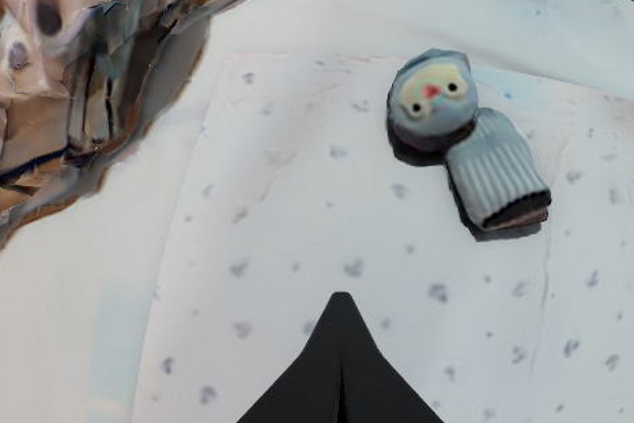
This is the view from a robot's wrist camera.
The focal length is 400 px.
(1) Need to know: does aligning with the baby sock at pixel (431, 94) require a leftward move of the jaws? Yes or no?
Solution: No.
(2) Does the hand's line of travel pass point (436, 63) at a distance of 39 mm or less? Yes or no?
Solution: No.
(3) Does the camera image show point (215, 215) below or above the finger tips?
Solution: Above.
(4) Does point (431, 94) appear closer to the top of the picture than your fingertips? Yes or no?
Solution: Yes.
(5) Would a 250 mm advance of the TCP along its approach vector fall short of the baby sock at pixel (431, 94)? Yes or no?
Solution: No.
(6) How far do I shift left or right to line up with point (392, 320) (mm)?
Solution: 23 mm right.
